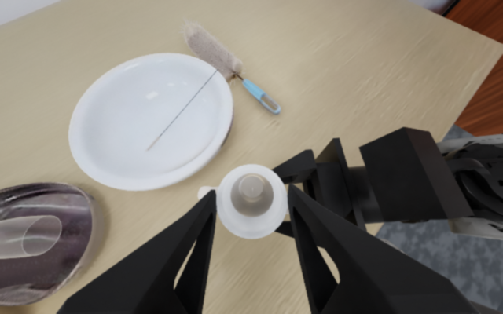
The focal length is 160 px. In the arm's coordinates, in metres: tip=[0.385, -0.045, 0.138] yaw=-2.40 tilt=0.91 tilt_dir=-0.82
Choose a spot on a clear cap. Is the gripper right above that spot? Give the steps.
Clear cap: at (13, 236)
Spot straight below the gripper: (252, 205)
Offset right in the image ~ -0.249 m
Offset up in the image ~ -0.027 m
Image right, in the arm's axes = (cos(yaw), sin(yaw)) = (cos(-2.40), sin(-2.40)) = (-0.737, -0.675)
Image up, in the arm's axes = (-sin(yaw), cos(yaw)) = (0.675, -0.737)
Move = offset right * image right + offset up * image up = -0.249 * (-0.737, -0.675) + (-0.027) * (0.675, -0.737) = (0.165, 0.188) m
Goal = tip + move = (0.385, -0.045) + (0.165, 0.188) = (0.550, 0.143) m
Length of the move = sqrt(0.165**2 + 0.188**2) = 0.250 m
Lined up (within 0.02 m)? 0.250 >= 0.02, so no
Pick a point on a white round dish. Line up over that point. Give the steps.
White round dish: at (108, 147)
Spot straight below the gripper: (252, 205)
Offset right in the image ~ -0.187 m
Offset up in the image ~ 0.077 m
Image right, in the arm's axes = (cos(yaw), sin(yaw)) = (cos(-2.40), sin(-2.40)) = (-0.737, -0.675)
Image up, in the arm's axes = (-sin(yaw), cos(yaw)) = (0.675, -0.737)
Move = offset right * image right + offset up * image up = -0.187 * (-0.737, -0.675) + 0.077 * (0.675, -0.737) = (0.190, 0.069) m
Goal = tip + move = (0.385, -0.045) + (0.190, 0.069) = (0.575, 0.024) m
Length of the move = sqrt(0.190**2 + 0.069**2) = 0.202 m
Lined up to begin with (within 0.02 m)? 0.202 >= 0.02, so no
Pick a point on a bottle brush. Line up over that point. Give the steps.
Bottle brush: at (222, 61)
Spot straight below the gripper: (252, 205)
Offset right in the image ~ -0.041 m
Offset up in the image ~ 0.225 m
Image right, in the arm's axes = (cos(yaw), sin(yaw)) = (cos(-2.40), sin(-2.40)) = (-0.737, -0.675)
Image up, in the arm's axes = (-sin(yaw), cos(yaw)) = (0.675, -0.737)
Move = offset right * image right + offset up * image up = -0.041 * (-0.737, -0.675) + 0.225 * (0.675, -0.737) = (0.182, -0.138) m
Goal = tip + move = (0.385, -0.045) + (0.182, -0.138) = (0.567, -0.183) m
Length of the move = sqrt(0.182**2 + (-0.138)**2) = 0.228 m
Lined up to begin with (within 0.02 m)? 0.228 >= 0.02, so no
